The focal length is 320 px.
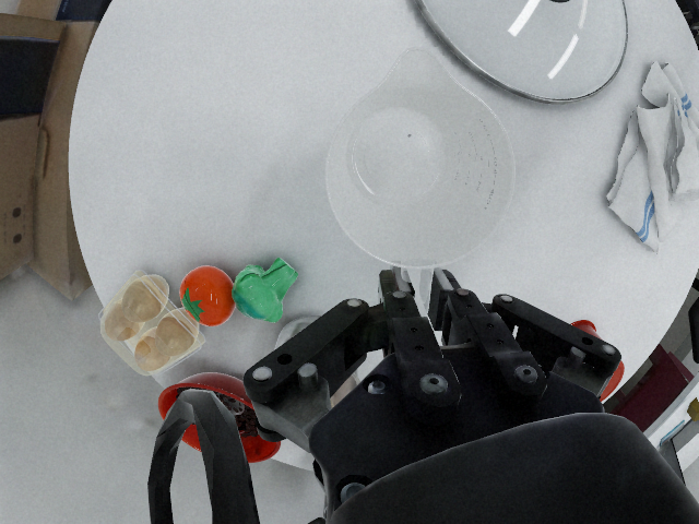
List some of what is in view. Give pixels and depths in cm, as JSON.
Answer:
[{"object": "toy tomato", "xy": [216, 287], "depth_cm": 26.9}, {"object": "white tea towel", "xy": [665, 167], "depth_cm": 23.8}, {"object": "clear plastic measuring jug", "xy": [433, 207], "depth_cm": 19.2}, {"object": "green toy vegetable", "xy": [252, 285], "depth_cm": 26.4}]

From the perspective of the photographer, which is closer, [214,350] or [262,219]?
[262,219]

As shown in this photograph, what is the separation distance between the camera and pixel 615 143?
0.794 feet

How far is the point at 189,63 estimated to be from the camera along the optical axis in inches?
8.77

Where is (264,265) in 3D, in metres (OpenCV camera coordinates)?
(-0.082, 0.004, 0.303)

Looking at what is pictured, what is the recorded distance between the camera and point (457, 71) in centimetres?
22.8

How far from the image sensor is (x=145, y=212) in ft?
0.92

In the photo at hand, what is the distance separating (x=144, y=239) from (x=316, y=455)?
318 millimetres

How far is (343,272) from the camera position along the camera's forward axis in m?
0.30

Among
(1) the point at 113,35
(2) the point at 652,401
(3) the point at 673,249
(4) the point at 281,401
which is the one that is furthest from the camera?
(2) the point at 652,401

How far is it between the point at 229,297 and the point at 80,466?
0.50 metres

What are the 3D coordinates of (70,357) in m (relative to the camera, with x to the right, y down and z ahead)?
(-0.609, 0.209, 0.488)

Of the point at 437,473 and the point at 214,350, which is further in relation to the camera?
the point at 214,350

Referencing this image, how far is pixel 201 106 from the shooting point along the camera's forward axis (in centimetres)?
24.0

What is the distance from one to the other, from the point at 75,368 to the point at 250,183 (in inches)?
24.25

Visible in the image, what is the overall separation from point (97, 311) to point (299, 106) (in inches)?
29.73

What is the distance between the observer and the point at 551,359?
9.8 cm

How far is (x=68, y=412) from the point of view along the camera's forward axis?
39.9 centimetres
